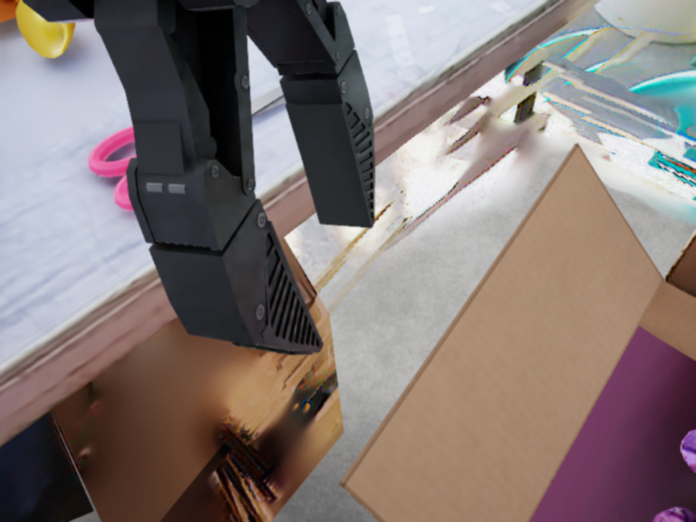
How far away from the viewer does the spot at pixel column 272, row 266 sit? A rough figure will do.
=> 17 cm
From the camera's point of view, which is nearer: the spot at pixel column 304, row 390 or the spot at pixel column 374, row 439?
=> the spot at pixel column 374, row 439
Depth reading at the spot at pixel column 197, row 501? A rough figure will do.
=> 53 cm
Tell me the distance from the viewpoint to the spot at pixel column 235, row 174. A rough figure will do.
=> 14 cm
Find the distance between the spot at pixel column 172, row 159 and the camera. A rough figure will do.
=> 13 cm
